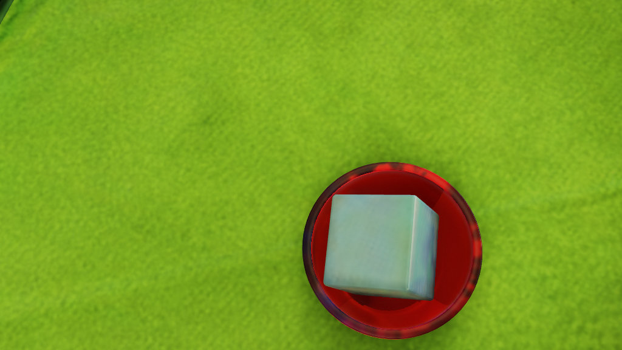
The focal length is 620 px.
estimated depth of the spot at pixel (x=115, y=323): 19 cm
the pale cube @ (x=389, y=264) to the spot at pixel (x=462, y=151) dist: 6 cm
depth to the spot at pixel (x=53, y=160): 21 cm
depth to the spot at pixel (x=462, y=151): 20 cm
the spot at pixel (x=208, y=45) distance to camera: 22 cm
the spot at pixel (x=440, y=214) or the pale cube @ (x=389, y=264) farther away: the spot at pixel (x=440, y=214)
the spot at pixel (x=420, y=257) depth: 16 cm
